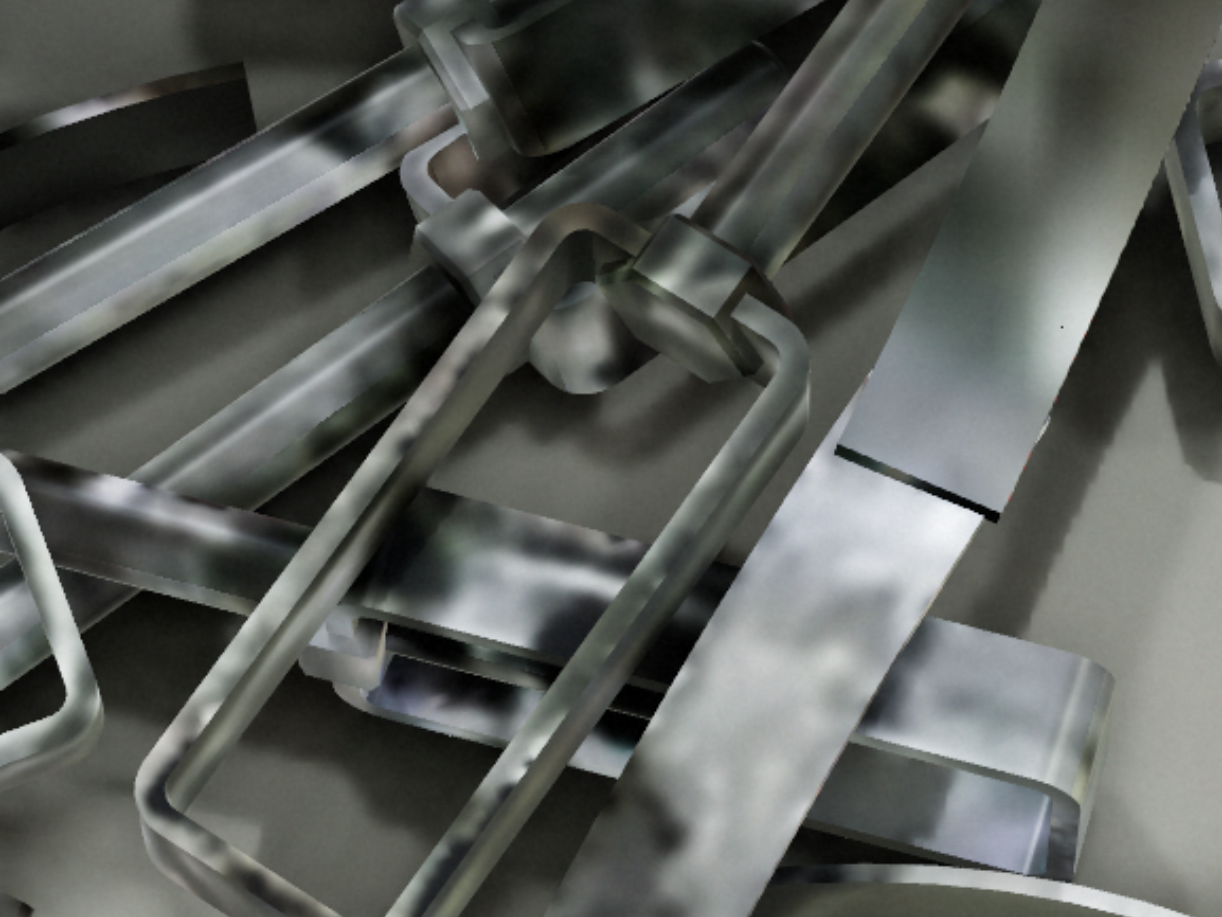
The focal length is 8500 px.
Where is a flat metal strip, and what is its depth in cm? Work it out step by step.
Position in the image: (824, 591)
Edges: (669, 689), (825, 779)
Apparent span = sqrt((825 - 669)^2 + (779 - 689)^2) = 180 px
Physical span ≈ 1.7 cm
Depth = focal length * physical span / apparent span = 8500 * 1.7 / 180 = 80.3 cm
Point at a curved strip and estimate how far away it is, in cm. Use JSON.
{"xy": [820, 903], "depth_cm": 79.9}
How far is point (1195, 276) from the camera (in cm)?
83.2
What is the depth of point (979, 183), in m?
0.806
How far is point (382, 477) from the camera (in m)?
0.778
